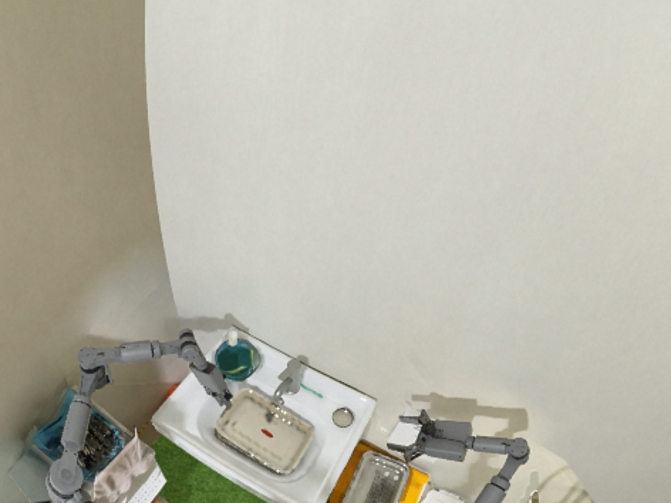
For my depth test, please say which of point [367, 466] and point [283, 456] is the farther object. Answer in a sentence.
Measured from the camera, the farther of point [367, 466] and point [283, 456] is point [367, 466].
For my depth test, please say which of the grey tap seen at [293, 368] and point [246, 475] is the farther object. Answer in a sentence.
Measured from the camera, the farther of the grey tap seen at [293, 368] and point [246, 475] is the grey tap seen at [293, 368].
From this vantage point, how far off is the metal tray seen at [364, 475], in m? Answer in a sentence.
Relative to the camera, the metal tray seen at [364, 475] sits at a depth of 1.39 m.
